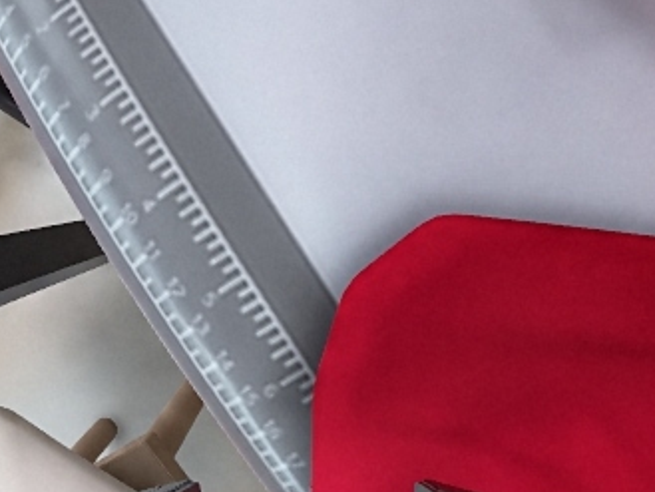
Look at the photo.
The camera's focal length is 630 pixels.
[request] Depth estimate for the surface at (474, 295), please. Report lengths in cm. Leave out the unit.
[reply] 13.4
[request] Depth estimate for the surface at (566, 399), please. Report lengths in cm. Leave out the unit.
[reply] 13.6
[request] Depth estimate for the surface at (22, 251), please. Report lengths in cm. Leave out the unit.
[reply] 56.4
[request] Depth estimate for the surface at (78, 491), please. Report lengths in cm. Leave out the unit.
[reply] 43.7
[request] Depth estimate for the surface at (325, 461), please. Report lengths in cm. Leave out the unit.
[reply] 13.8
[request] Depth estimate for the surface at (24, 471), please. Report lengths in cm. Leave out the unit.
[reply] 42.7
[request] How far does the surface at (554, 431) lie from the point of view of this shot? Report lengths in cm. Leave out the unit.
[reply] 13.7
